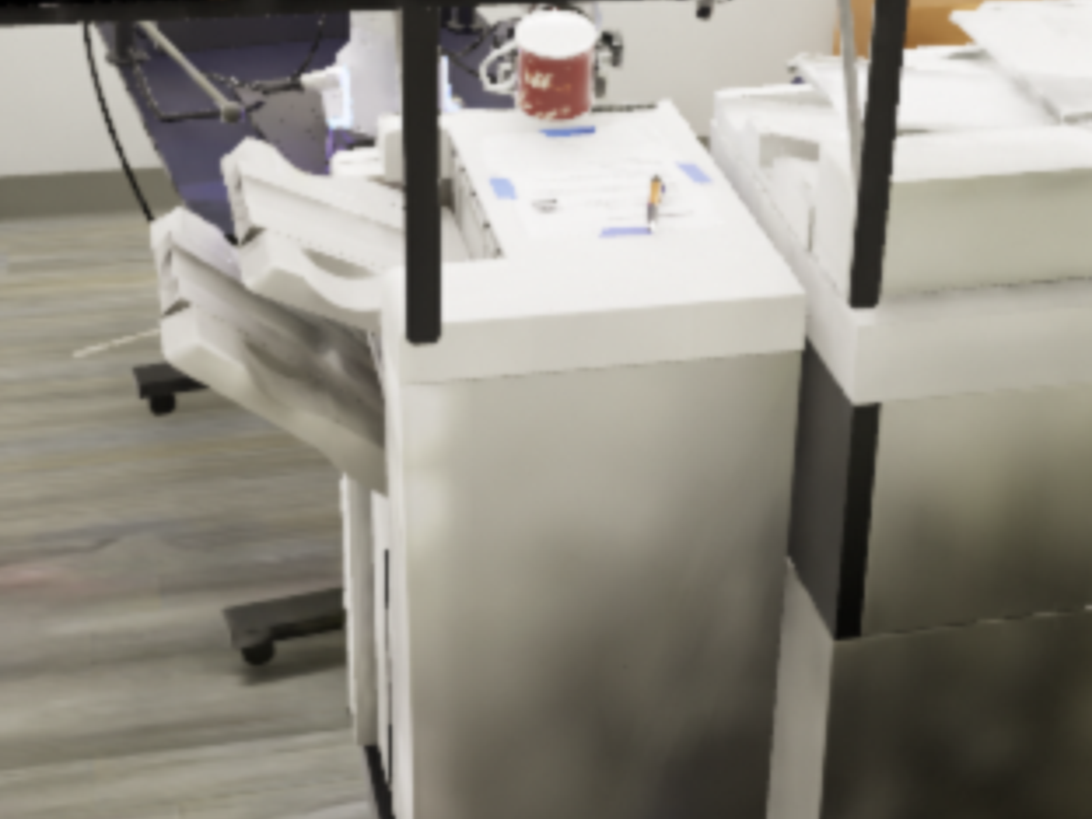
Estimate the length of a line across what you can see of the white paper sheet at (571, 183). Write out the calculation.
True size ≈ 23.8 cm
Endpoints: (493, 193), (699, 169)
Apparent size = sqrt((699 - 493)^2 + (193 - 169)^2) = 207 px
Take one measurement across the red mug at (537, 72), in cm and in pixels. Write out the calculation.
True size ≈ 12.5 cm
Endpoints: (537, 11), (537, 122)
Apparent size = 122 - 11 = 111 px
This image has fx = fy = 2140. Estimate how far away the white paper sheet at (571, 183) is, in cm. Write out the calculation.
Distance = focal length * true size / apparent size = 2140 * 23.8 / 207 = 246.0 cm
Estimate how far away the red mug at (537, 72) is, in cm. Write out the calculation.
Distance = focal length * true size / apparent size = 2140 * 12.5 / 111 = 241.0 cm
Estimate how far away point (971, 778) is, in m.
2.323
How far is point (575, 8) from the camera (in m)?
2.508
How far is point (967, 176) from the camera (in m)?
2.041
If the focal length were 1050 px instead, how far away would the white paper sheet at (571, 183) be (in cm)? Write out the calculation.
Distance = focal length * true size / apparent size = 1050 * 23.8 / 207 = 120.7 cm
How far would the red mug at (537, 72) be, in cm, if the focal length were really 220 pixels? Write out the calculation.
Distance = focal length * true size / apparent size = 220 * 12.5 / 111 = 24.8 cm
